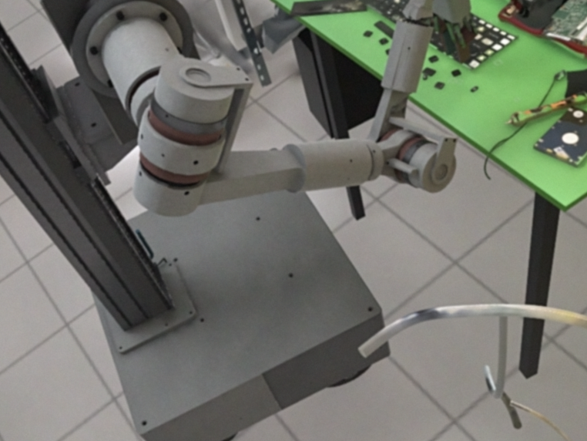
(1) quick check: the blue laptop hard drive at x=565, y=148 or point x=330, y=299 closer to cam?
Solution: The blue laptop hard drive at x=565, y=148, by the look of it.
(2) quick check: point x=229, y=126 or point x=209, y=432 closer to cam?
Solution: Point x=229, y=126, by the look of it.
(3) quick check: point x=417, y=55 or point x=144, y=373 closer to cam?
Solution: Point x=417, y=55, by the look of it.
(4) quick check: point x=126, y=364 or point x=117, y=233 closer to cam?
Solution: Point x=117, y=233, by the look of it.
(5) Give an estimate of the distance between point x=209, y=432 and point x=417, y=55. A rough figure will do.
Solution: Approximately 3 ft.
